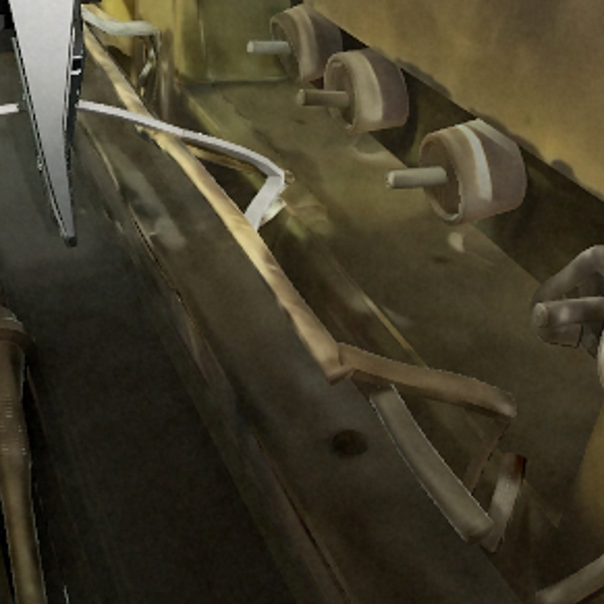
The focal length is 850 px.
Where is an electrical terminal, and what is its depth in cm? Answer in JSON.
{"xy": [488, 177], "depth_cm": 37.9}
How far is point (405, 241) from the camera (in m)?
0.43
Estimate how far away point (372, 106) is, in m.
0.46
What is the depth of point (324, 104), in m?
0.47
